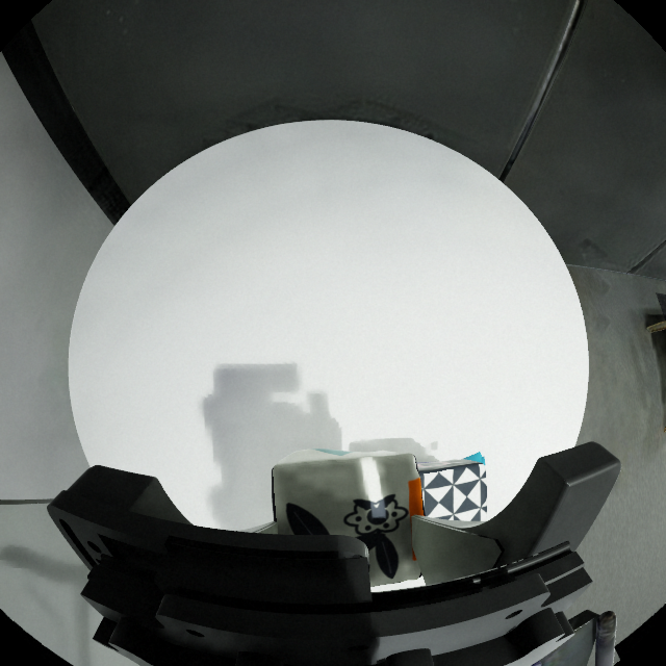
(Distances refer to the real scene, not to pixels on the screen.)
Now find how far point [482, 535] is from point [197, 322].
I get 44.6 cm.
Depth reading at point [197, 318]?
Close to 42.9 cm.
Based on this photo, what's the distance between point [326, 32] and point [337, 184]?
Looks like 44.0 cm.
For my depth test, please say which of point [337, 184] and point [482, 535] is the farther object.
Point [337, 184], it's more distant.
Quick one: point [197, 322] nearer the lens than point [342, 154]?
yes
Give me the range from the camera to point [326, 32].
46.3 cm.
